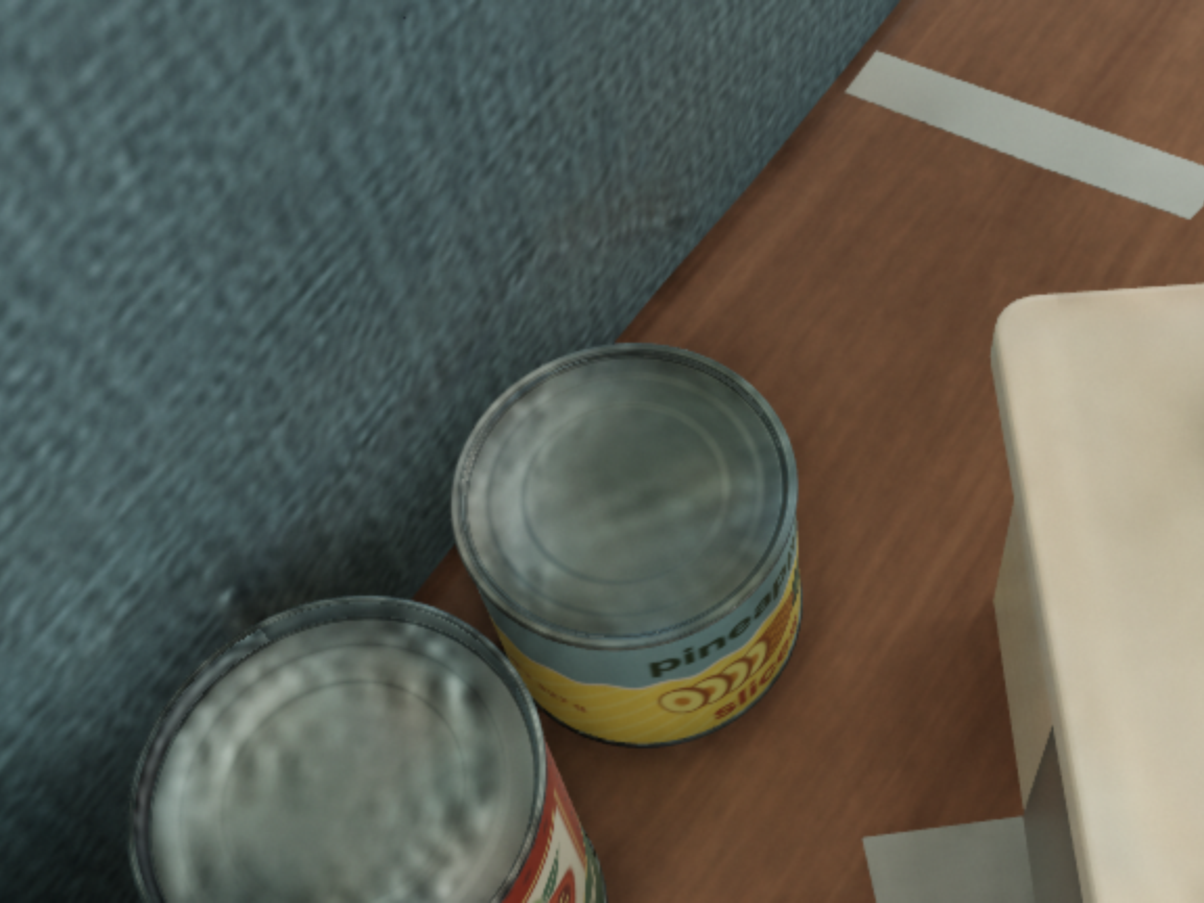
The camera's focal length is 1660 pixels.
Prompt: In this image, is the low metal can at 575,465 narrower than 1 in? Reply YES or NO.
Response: NO.

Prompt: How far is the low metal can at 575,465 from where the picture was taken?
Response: Somewhere near 12.3 in.

